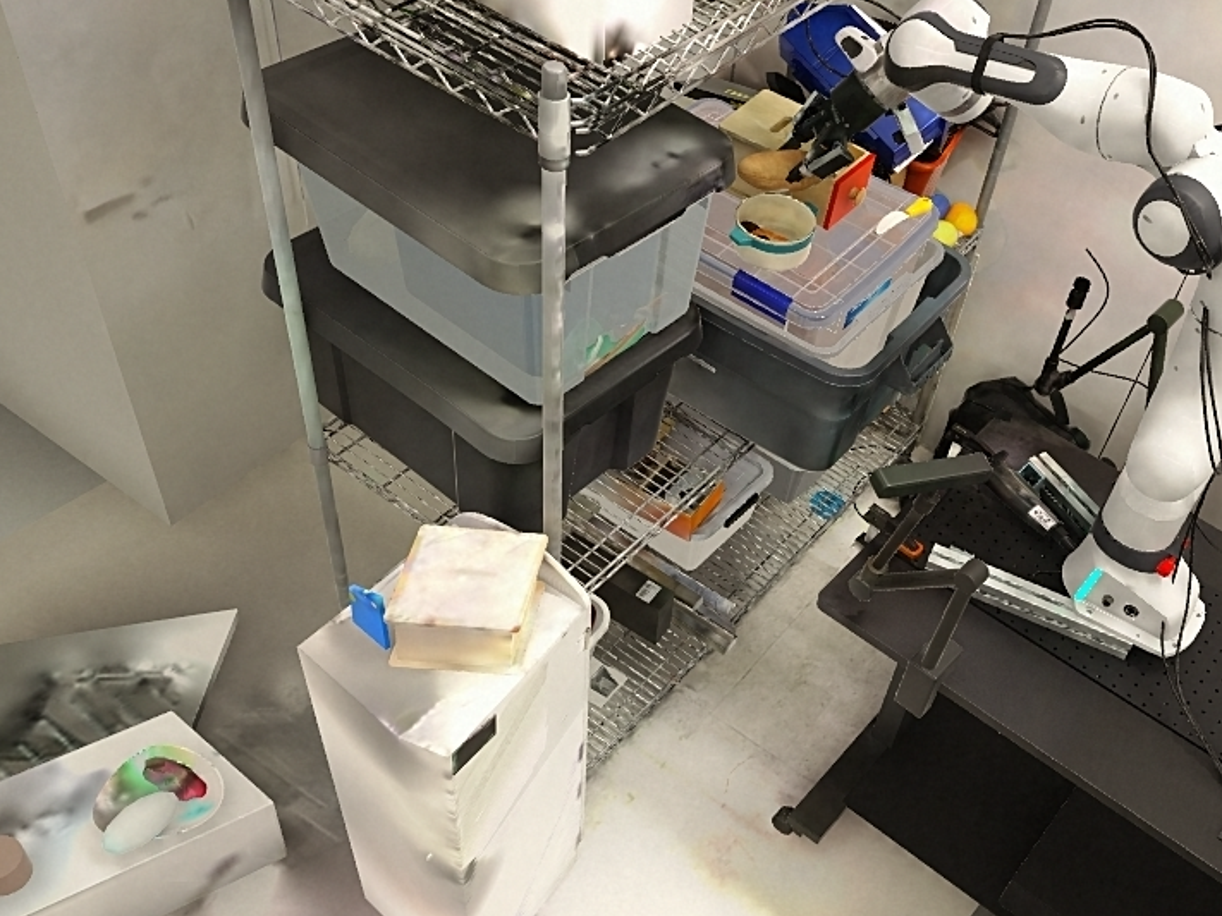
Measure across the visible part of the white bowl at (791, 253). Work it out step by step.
Actual size ≈ 12.1 cm
Edges: (733, 221), (811, 242)
Size in the image = sqrt((811 - 733)^2 + (242 - 221)^2) = 81 px
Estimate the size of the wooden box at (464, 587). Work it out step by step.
Actual size ≈ 19.4 cm
Edges: (458, 671), (469, 528)
Size in the image = sqrt((469 - 458)^2 + (671 - 528)^2) = 143 px
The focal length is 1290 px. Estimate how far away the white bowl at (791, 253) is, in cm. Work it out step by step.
Distance = focal length * actual size / size in the image = 1290 * 12.1 / 81 = 192.7 cm
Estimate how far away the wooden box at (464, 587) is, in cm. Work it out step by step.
Distance = focal length * actual size / size in the image = 1290 * 19.4 / 143 = 175.0 cm
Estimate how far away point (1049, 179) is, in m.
2.629
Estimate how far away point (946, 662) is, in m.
1.873
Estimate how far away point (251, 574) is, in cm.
273.2
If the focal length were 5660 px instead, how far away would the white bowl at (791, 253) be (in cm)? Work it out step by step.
Distance = focal length * actual size / size in the image = 5660 * 12.1 / 81 = 845.5 cm
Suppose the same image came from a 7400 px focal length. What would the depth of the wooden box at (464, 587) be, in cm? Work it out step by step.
Distance = focal length * actual size / size in the image = 7400 * 19.4 / 143 = 1003.9 cm
